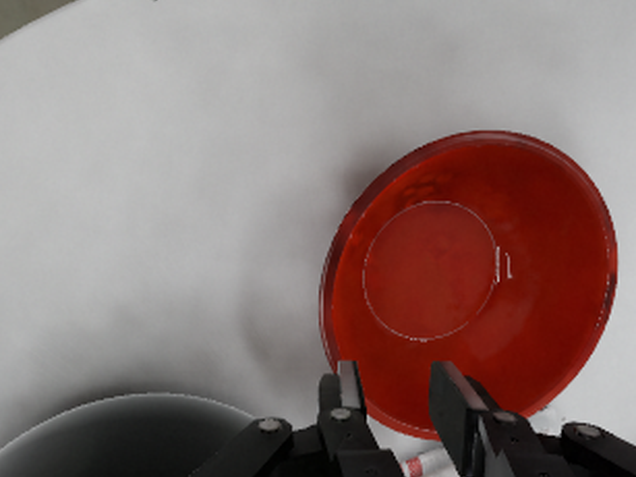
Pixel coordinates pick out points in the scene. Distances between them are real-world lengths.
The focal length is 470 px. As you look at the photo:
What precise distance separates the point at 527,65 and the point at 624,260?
14.8 cm

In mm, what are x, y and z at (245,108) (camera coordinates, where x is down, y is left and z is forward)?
(-68, 39, 253)

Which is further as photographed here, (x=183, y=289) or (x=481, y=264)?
(x=481, y=264)

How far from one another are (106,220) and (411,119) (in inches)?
6.98

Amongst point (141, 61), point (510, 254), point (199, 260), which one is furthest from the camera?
point (510, 254)

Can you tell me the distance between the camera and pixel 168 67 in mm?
241

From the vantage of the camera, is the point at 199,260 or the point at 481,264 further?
the point at 481,264

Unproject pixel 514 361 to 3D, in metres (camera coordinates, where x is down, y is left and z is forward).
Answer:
(0.074, -0.117, 0.278)

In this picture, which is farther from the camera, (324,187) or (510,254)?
(510,254)

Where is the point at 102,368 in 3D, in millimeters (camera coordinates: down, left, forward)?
(74, 124, 260)

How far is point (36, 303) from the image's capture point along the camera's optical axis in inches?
9.72

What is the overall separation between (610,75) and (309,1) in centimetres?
18.7

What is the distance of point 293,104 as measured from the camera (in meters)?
0.257

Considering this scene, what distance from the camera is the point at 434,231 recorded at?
0.926 feet

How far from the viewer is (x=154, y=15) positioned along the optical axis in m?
0.236

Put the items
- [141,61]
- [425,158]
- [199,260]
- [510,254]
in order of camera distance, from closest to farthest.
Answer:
[425,158], [141,61], [199,260], [510,254]

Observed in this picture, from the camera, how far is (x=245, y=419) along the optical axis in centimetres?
25.5

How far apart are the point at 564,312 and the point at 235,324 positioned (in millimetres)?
191

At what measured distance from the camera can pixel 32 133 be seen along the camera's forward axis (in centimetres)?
23.3

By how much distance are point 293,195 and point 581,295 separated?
171 millimetres

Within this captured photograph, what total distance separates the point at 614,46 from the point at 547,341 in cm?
17.9

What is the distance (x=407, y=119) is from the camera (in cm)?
27.2

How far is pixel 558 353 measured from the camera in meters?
0.266
